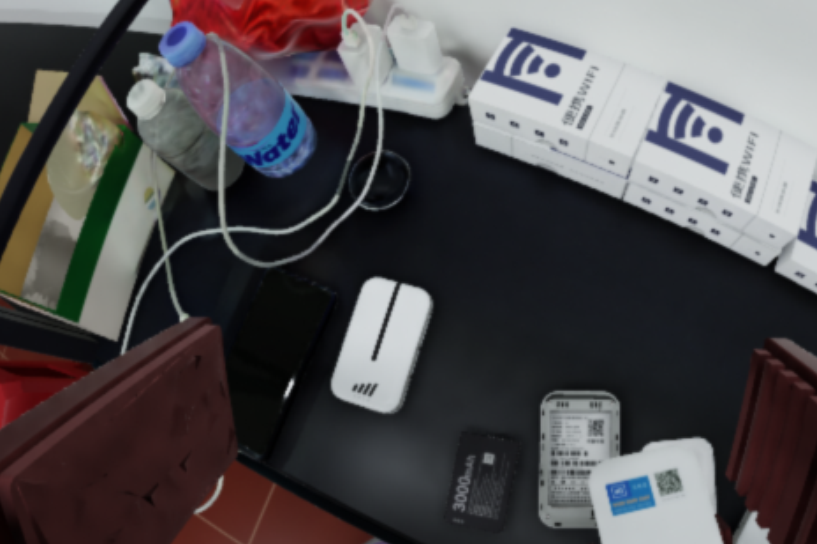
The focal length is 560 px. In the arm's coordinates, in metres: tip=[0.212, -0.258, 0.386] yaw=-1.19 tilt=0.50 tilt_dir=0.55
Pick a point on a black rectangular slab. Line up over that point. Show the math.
Black rectangular slab: pixel (261, 400)
Going straight down, the gripper lands at: (524, 431)
Gap right in the picture ~ -0.227 m
Gap up in the picture ~ 0.014 m
Picture right, in the arm's axes = (cos(yaw), sin(yaw)) = (cos(-1.19), sin(-1.19)) = (0.372, -0.928)
Picture up, in the arm's axes = (-sin(yaw), cos(yaw)) = (0.928, 0.372)
Move = gap right * picture right + gap up * picture up = -0.227 * (0.372, -0.928) + 0.014 * (0.928, 0.372) = (-0.071, 0.216) m
Goal = tip + move = (0.212, -0.258) + (-0.071, 0.216) = (0.141, -0.042) m
Distance to move = sqrt((-0.071)**2 + 0.216**2) = 0.227 m
Lined up already (within 0.02 m)? 0.227 >= 0.02, so no
